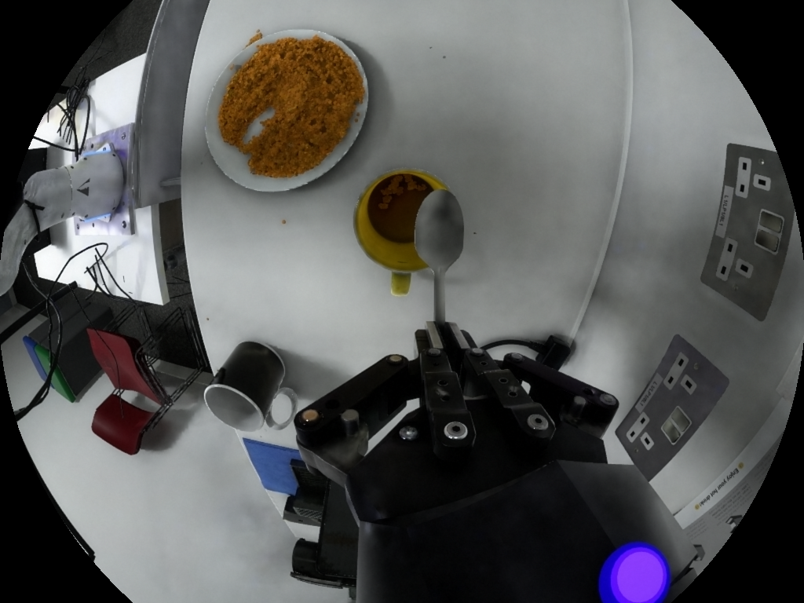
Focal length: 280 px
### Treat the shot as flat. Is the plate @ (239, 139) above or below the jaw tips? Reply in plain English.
The plate @ (239, 139) appears above the jaw tips in the shot.

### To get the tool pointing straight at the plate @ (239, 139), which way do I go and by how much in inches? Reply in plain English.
The alignment correction needed for the plate @ (239, 139) in the tool frame is 8 inches to the left and 7 inches up.

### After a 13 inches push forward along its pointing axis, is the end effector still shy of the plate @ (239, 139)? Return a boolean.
false

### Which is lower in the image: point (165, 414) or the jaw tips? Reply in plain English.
Point (165, 414) is lower in the image.

